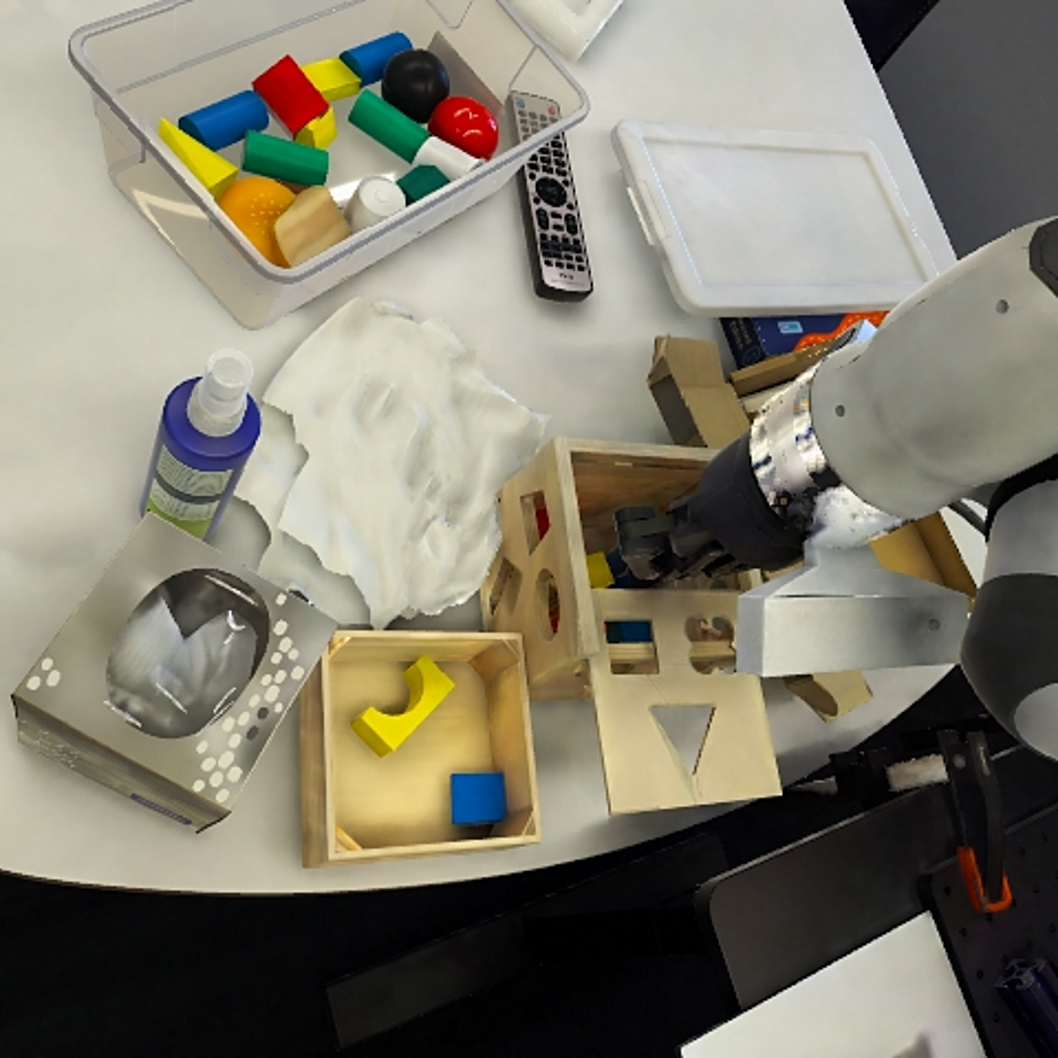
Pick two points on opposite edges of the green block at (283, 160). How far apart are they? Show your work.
Physical span ≈ 6.2 cm
Endpoints: (242, 149), (328, 172)
Span in pixels = √((328 − 242)² + (172 − 149)²) = 89 px
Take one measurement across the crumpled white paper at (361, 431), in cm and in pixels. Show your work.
Physical span ≈ 19.6 cm
Endpoints: (285, 363), (495, 551)
Span in pixels = √((495 − 285)² + (551 − 363)²) = 282 px
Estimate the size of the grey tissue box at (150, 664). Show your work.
Physical span ≈ 11.1 cm
Endpoints: (69, 617), (272, 736)
Span in pixels = √((272 − 69)² + (736 − 617)²) = 235 px
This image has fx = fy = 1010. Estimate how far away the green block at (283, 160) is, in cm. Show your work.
Depth = focal length × physical span ÷ span in pixels = 1010 × 6.2 ÷ 89 = 70.4 cm
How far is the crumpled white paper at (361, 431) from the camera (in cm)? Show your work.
Depth = focal length × physical span ÷ span in pixels = 1010 × 19.6 ÷ 282 = 70.2 cm
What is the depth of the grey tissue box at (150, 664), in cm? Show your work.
Depth = focal length × physical span ÷ span in pixels = 1010 × 11.1 ÷ 235 = 47.7 cm
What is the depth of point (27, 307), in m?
0.66
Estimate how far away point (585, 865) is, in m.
1.50
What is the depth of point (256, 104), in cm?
75.1
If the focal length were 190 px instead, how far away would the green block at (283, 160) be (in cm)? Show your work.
Depth = focal length × physical span ÷ span in pixels = 190 × 6.2 ÷ 89 = 13.2 cm
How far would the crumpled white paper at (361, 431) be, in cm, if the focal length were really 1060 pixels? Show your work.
Depth = focal length × physical span ÷ span in pixels = 1060 × 19.6 ÷ 282 = 73.7 cm
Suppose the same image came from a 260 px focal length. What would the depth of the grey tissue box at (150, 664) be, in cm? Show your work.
Depth = focal length × physical span ÷ span in pixels = 260 × 11.1 ÷ 235 = 12.3 cm
